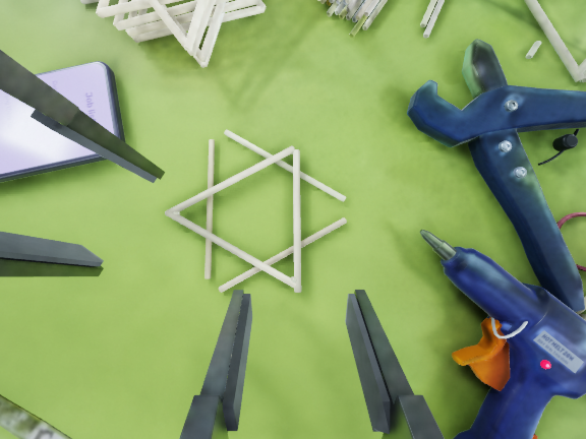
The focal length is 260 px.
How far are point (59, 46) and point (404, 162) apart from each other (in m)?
0.277

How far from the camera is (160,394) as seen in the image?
17.1cm

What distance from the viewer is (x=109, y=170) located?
18.9cm

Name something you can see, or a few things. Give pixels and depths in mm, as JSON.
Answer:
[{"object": "blue hot glue gun", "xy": [513, 349], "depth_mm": 165}, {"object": "skewer star", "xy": [194, 40], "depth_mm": 163}, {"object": "blue pipe cutter", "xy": [488, 121], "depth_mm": 178}]

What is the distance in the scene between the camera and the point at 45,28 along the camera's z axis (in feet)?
0.649

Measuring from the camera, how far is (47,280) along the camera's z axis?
17.8cm

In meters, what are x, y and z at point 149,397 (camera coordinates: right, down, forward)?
(-0.096, 0.118, 0.170)

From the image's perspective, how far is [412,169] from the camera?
192mm

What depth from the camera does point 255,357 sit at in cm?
17.8

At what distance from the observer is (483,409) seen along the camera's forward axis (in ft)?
0.556

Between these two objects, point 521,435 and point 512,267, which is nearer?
point 521,435

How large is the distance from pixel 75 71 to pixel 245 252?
0.181 meters

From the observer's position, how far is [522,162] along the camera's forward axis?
17.8cm

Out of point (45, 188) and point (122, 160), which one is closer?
point (122, 160)

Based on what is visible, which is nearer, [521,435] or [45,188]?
[521,435]

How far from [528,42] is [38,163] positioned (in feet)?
1.197

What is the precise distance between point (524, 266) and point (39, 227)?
0.343 metres

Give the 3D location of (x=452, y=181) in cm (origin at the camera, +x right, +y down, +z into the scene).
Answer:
(11.2, -2.7, 19.1)
